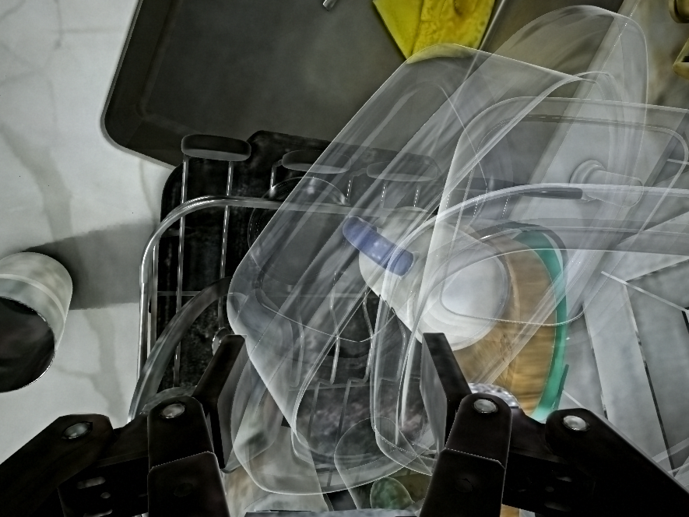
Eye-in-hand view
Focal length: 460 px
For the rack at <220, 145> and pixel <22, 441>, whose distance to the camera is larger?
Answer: Pixel <22, 441> sits farther back.
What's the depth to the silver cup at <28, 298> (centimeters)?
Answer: The silver cup at <28, 298> sits about 28.8 centimeters away.
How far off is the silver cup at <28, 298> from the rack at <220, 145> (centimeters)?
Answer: ~16.2 centimeters
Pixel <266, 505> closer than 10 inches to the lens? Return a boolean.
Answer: False
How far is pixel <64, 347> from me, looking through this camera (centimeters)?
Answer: Close to 39.4 centimeters.
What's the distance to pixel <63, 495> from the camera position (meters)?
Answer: Around 0.097 meters.
